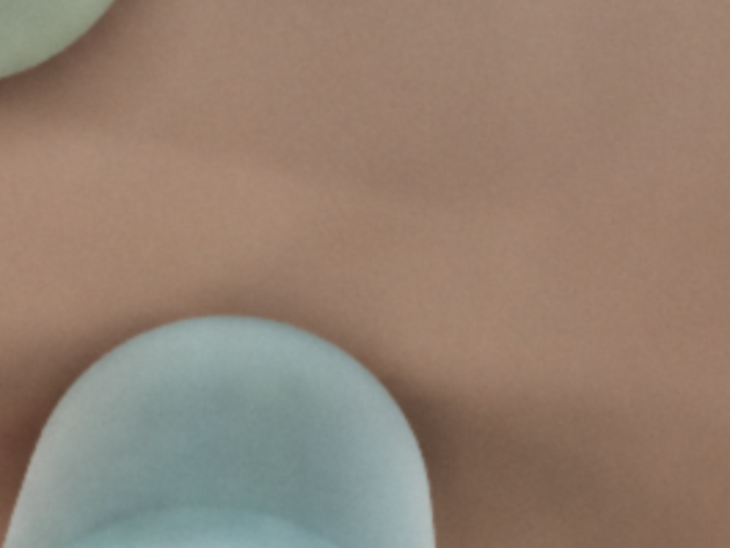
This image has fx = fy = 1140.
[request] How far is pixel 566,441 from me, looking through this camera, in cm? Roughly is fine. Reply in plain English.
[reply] Pixel 566,441 is at a depth of 22 cm.
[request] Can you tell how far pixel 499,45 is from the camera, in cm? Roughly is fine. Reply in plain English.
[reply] In camera coordinates, pixel 499,45 has a depth of 21 cm.
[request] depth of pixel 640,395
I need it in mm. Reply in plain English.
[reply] From the lens, pixel 640,395 is about 220 mm away.
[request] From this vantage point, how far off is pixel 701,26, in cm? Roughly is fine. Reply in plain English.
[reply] The z-distance from the camera to pixel 701,26 is 21 cm.
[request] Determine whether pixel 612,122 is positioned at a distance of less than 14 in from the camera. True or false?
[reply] True.
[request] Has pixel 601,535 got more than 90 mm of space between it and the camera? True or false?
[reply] True.
